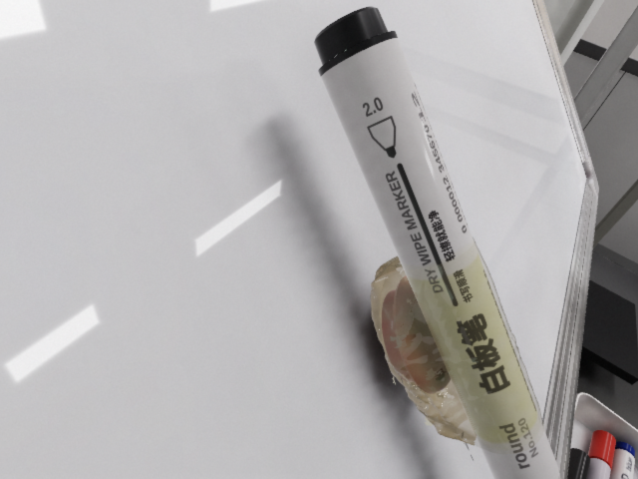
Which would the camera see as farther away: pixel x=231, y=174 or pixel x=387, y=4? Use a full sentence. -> Ranking pixel x=231, y=174 and pixel x=387, y=4 by depth, the farther comes out as pixel x=387, y=4.
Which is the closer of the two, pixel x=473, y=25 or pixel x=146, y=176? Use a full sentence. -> Looking at pixel x=473, y=25 and pixel x=146, y=176, the camera sits closer to pixel x=146, y=176.
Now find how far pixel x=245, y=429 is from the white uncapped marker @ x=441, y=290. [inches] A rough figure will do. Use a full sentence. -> Pixel x=245, y=429 lies at a distance from the white uncapped marker @ x=441, y=290 of about 2 inches.
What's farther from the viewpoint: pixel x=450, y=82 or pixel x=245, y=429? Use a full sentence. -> Of the pair pixel x=450, y=82 and pixel x=245, y=429, the one farther out is pixel x=450, y=82.
